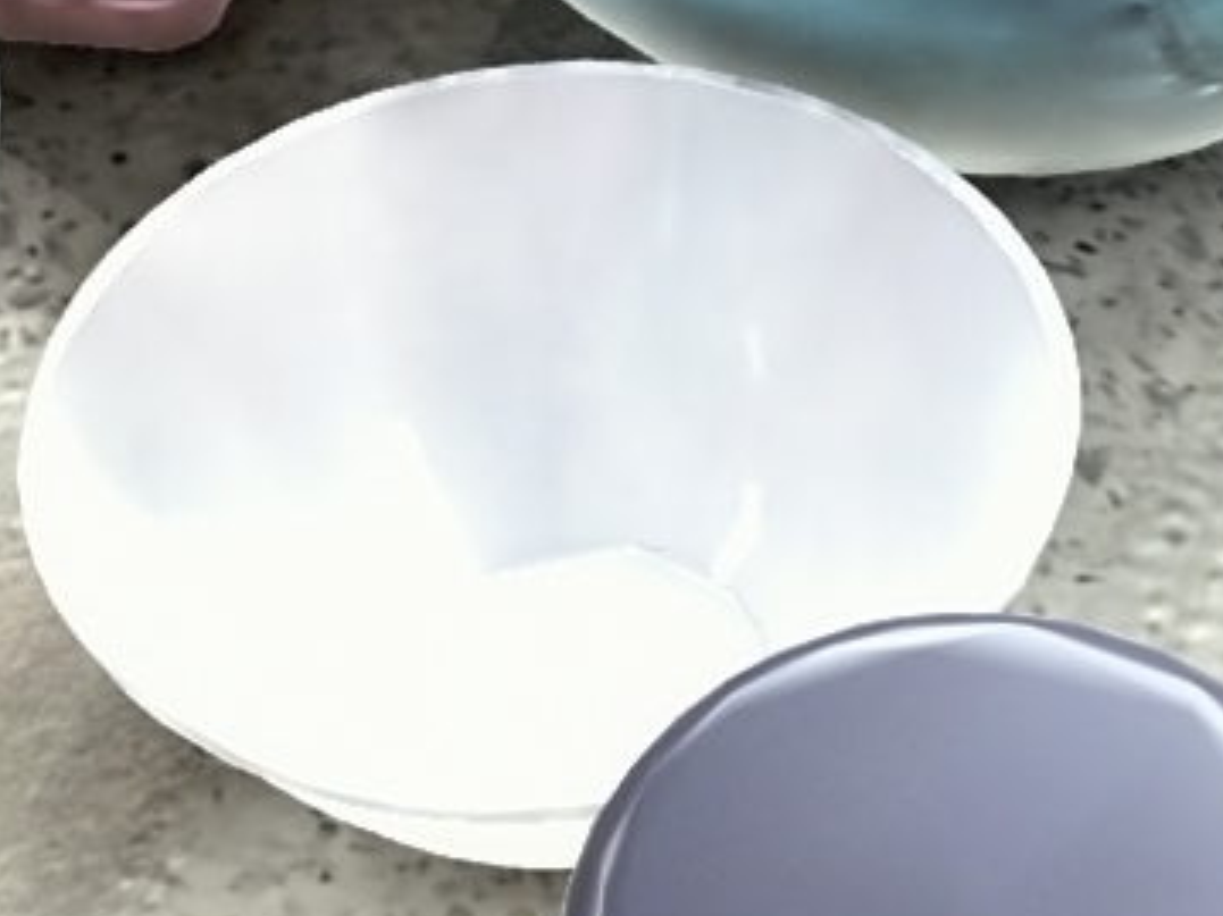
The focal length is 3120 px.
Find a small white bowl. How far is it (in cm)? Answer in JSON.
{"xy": [482, 379], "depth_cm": 44.1}
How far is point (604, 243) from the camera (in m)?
0.44
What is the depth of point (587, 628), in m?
0.43
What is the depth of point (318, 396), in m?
0.43
